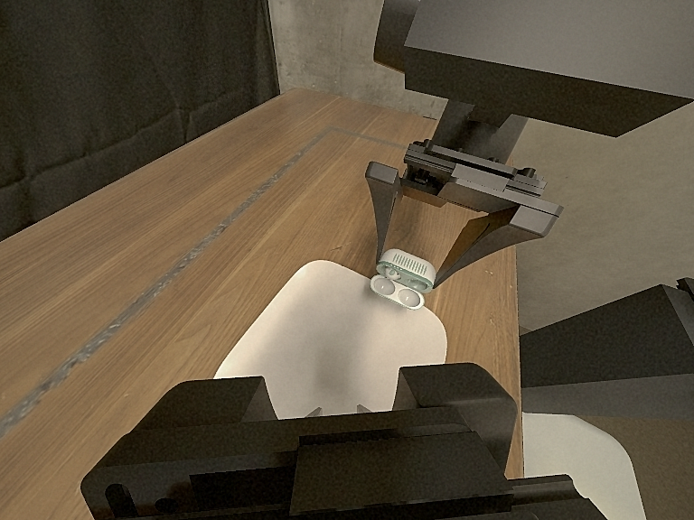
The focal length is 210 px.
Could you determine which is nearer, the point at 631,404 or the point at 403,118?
the point at 631,404

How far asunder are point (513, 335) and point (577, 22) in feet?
1.018

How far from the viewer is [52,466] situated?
0.605ft

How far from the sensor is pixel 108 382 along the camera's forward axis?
0.221m

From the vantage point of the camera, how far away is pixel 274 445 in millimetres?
32

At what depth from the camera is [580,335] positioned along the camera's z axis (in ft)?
1.421

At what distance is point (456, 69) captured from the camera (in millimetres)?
82

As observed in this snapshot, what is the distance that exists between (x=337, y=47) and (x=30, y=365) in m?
0.924

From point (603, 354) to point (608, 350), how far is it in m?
0.011

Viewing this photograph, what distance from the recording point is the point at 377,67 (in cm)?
63.1

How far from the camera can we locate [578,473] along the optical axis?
577 millimetres

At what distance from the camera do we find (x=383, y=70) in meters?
0.630

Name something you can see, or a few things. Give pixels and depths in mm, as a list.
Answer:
- white earbud case (417, 278): 207 mm

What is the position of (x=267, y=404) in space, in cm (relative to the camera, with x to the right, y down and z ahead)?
(-1.9, 3.4, 4.8)

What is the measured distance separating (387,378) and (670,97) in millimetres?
252

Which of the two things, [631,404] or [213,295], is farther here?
[631,404]

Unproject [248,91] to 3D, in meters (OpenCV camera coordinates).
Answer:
(-0.298, -0.513, 0.633)

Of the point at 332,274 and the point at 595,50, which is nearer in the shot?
the point at 595,50
